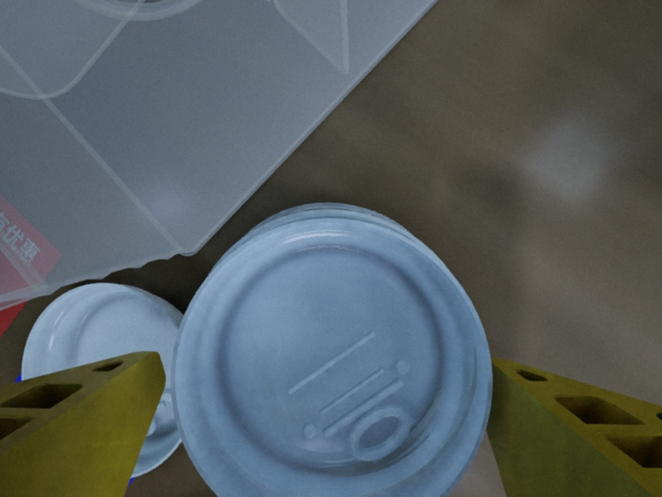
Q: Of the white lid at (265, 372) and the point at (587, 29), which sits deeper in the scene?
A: point at (587, 29)
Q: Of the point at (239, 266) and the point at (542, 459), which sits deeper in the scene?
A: point at (239, 266)
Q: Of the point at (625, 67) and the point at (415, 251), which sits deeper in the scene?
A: point at (625, 67)
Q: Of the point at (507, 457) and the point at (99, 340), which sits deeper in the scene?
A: point at (99, 340)
